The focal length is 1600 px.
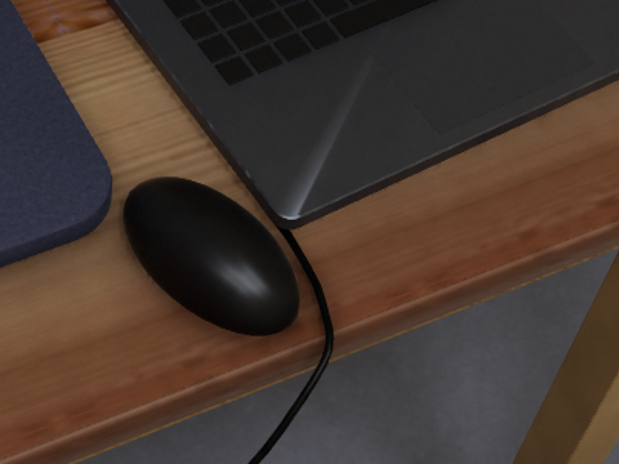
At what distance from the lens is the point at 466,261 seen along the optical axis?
0.82 metres

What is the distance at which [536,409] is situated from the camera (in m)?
1.67

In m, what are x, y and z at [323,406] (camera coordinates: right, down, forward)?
(0.014, 0.178, 1.635)

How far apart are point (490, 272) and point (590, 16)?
0.608 ft

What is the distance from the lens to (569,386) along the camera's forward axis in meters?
1.20

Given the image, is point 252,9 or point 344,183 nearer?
point 344,183

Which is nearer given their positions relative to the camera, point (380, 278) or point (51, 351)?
point (51, 351)

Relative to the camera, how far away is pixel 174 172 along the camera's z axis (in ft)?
2.74

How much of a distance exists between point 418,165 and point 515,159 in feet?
0.20

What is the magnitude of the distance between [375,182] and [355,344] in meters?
0.09

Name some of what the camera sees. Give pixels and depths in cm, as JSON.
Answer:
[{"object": "mouse", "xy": [246, 274], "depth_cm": 76.8}, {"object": "black cable", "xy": [272, 441], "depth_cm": 77.9}]

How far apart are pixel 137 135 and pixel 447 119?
6.50 inches

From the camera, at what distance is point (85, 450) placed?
0.76m

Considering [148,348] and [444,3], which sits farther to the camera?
[444,3]

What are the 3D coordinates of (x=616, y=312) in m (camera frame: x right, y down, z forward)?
(0.212, 0.056, 1.106)

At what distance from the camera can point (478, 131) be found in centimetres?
85.7

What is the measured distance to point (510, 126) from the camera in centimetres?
87.1

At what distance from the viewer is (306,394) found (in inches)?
30.48
